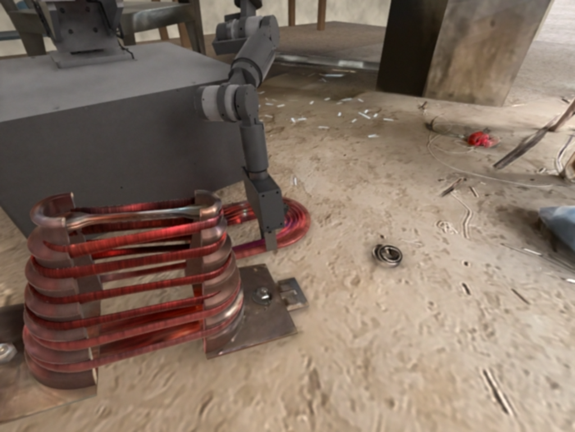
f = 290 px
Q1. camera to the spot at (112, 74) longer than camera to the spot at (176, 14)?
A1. no

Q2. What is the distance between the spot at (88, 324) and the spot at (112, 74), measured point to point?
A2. 60 centimetres

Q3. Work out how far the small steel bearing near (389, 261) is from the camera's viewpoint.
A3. 62 centimetres

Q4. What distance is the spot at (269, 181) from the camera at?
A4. 55 centimetres

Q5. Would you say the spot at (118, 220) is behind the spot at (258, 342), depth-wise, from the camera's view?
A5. no

